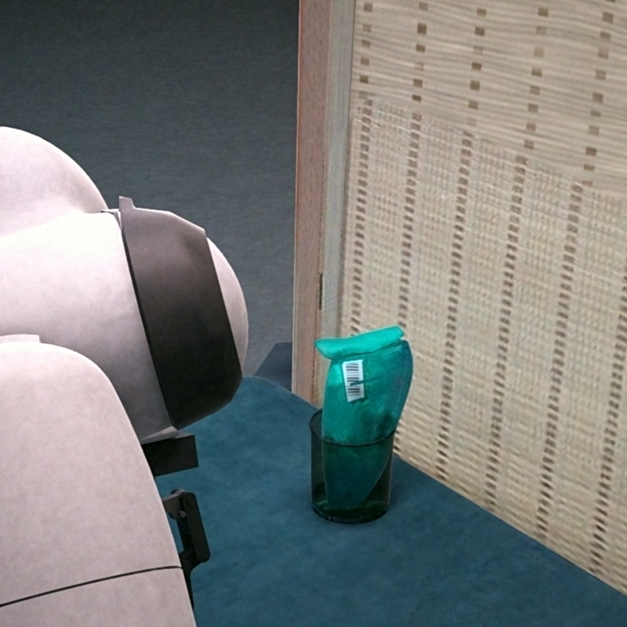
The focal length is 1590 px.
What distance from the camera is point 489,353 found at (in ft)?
5.600

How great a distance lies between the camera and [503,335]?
1687mm

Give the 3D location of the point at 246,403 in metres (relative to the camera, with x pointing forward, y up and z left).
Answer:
(1.823, -0.104, 0.077)

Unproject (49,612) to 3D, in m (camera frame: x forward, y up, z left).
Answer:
(0.591, -0.111, 0.098)

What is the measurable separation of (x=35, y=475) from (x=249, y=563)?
947 millimetres

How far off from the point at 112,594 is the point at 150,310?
14.9 cm

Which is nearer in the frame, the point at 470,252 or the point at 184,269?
the point at 184,269

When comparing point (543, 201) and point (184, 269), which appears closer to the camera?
point (184, 269)

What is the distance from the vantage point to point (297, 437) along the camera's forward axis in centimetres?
175.5

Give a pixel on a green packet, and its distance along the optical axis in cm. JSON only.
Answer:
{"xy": [355, 379], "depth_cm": 154.7}

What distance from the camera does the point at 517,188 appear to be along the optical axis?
1.616m

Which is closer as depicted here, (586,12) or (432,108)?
(586,12)

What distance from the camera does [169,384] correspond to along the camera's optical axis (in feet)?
2.337

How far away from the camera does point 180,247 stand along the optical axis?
719mm

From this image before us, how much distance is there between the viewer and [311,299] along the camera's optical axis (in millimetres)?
2065

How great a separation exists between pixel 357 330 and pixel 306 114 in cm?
41.4

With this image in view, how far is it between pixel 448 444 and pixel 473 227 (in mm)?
266

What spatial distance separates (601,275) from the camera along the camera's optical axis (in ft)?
5.222
